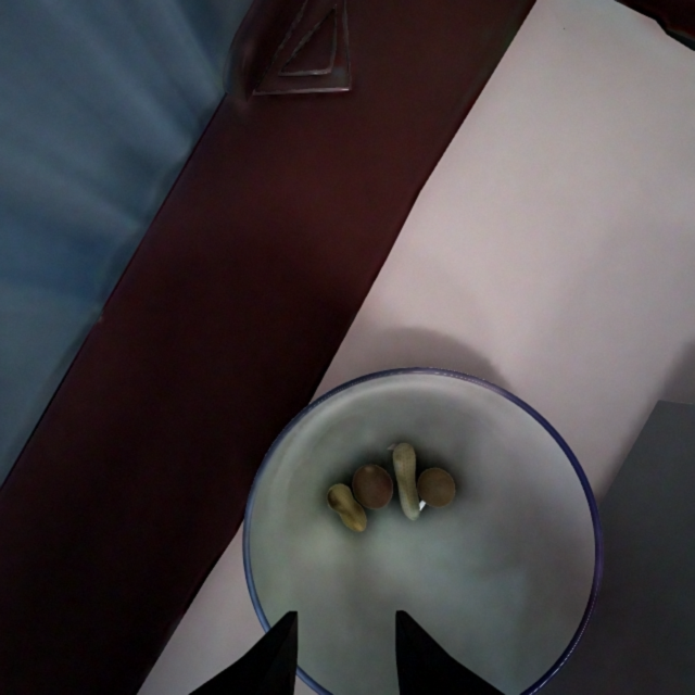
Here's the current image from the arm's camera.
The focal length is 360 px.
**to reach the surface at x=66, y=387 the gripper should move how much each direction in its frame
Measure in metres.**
0.175 left / 0.061 up / 0.117 forward

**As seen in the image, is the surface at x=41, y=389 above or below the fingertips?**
above

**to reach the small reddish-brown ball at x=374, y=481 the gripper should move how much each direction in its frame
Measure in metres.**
0.014 right / 0.017 up / 0.076 forward

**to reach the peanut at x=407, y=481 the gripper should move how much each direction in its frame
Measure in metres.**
0.032 right / 0.014 up / 0.084 forward

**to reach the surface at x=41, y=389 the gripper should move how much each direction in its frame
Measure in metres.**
0.203 left / 0.058 up / 0.131 forward

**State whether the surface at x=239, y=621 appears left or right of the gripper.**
left

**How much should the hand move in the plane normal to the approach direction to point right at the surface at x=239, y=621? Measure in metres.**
0.063 left / 0.076 down

